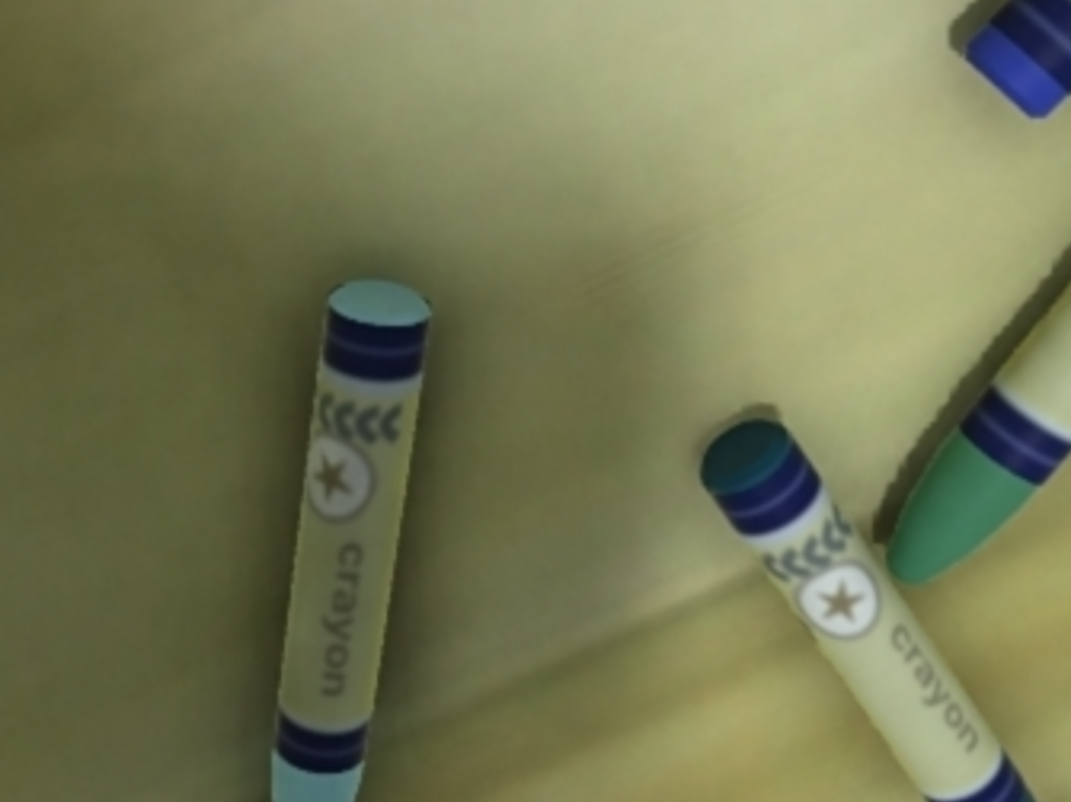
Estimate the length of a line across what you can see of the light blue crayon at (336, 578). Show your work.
Actual size: about 1.0 cm
Edge pixels: (294, 572), (389, 586)
Size in the image = sqrt((389 - 294)^2 + (586 - 572)^2) = 96 px
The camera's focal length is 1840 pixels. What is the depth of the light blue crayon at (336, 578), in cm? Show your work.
Distance = focal length * actual size / size in the image = 1840 * 1.0 / 96 = 19.2 cm
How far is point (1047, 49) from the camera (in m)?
0.165
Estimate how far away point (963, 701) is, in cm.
20.1
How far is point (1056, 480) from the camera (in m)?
0.197
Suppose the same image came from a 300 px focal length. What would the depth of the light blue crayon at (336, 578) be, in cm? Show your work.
Distance = focal length * actual size / size in the image = 300 * 1.0 / 96 = 3.1 cm
